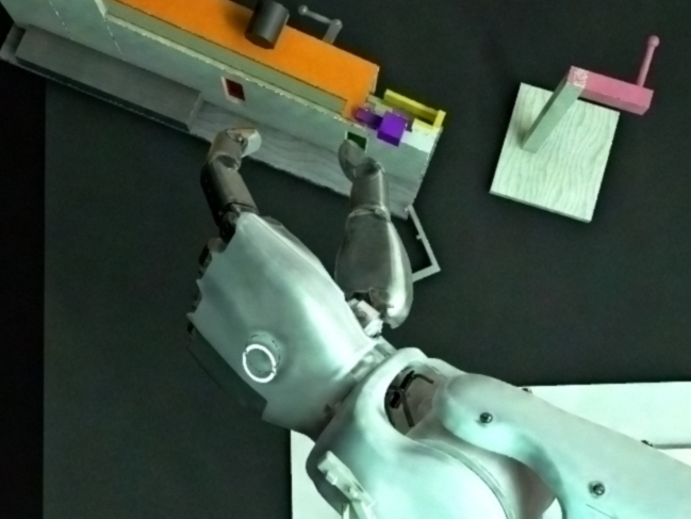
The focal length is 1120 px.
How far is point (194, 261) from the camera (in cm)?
84.7
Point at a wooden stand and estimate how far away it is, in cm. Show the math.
Position in the image: (535, 166)
Endpoints: (516, 97), (616, 127)
Size in pixels = sqrt((616 - 516)**2 + (127 - 97)**2) = 104 px
Physical size ~ 8.1 cm
Depth = focal length * physical size / size in pixels = 1120 * 8.1 / 104 = 87.2 cm
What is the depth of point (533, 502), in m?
0.533
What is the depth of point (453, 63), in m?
0.882
